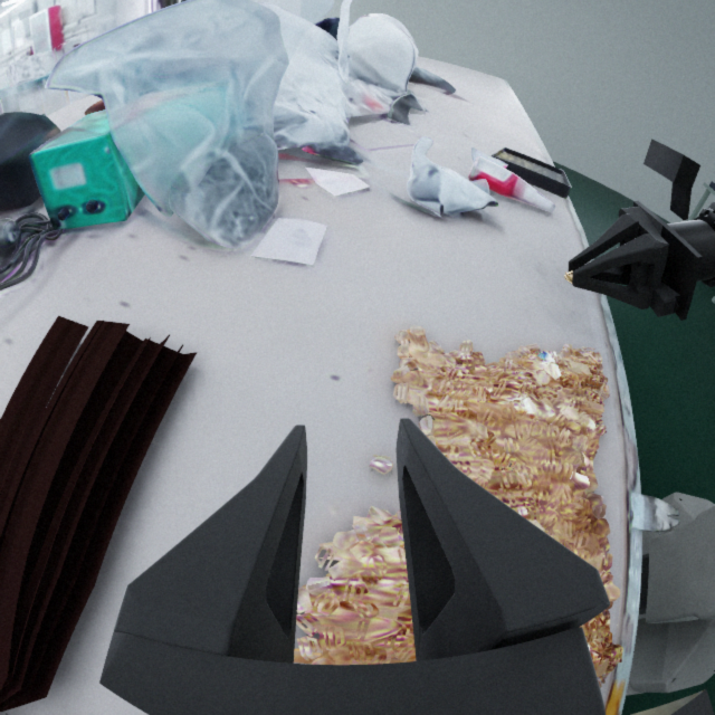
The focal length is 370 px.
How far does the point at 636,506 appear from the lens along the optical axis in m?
0.19

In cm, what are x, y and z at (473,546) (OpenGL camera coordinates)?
(1.9, -3.0, -5.2)

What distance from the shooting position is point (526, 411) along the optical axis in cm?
21.2

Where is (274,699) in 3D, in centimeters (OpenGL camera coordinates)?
(-1.0, -4.3, -3.1)

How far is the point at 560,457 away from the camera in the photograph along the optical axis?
199 millimetres

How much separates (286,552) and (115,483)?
0.13 metres

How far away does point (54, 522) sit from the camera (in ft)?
0.42

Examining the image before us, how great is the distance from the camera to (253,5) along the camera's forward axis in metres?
0.19

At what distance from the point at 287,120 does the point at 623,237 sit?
0.40 m

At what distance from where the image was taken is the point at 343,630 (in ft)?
0.44

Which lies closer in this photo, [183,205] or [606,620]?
[606,620]

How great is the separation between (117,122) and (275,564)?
0.36 m

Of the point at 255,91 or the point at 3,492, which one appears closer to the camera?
the point at 3,492

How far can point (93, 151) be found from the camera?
0.800ft

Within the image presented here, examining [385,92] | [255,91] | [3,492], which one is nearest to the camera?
[3,492]

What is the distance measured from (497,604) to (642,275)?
31.5 centimetres

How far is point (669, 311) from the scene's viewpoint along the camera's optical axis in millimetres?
230
